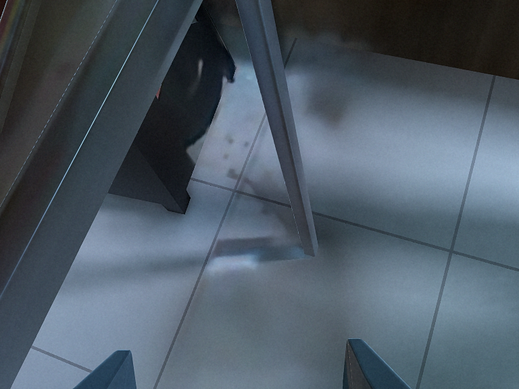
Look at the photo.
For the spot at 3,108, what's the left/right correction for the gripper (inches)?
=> 4.7 in to the left, roughly.
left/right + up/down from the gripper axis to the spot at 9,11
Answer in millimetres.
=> You'd move 110 mm to the left and 45 mm up.
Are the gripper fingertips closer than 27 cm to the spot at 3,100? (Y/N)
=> Y.
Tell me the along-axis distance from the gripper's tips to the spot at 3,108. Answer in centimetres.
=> Something like 17.0 cm.
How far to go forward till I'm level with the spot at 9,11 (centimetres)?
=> 17.6 cm ahead.
